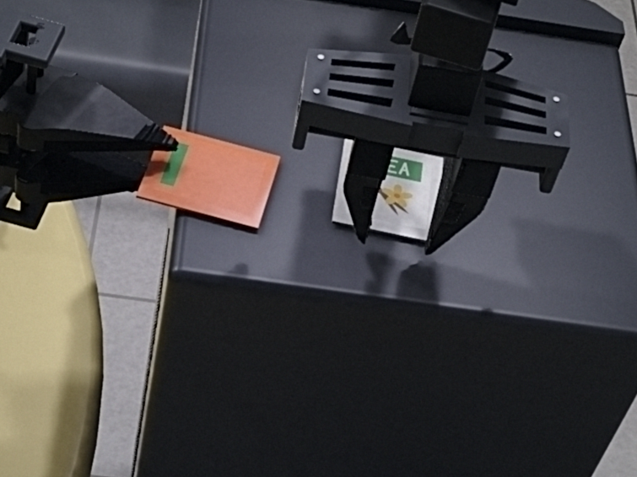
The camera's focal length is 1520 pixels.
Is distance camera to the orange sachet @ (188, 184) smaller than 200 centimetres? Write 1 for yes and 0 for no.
1
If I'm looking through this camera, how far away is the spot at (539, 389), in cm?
93.7 centimetres
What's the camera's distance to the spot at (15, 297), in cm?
115.7 centimetres
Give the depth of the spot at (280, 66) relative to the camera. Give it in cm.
100.4 centimetres
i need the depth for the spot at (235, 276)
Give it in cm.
87.4 centimetres
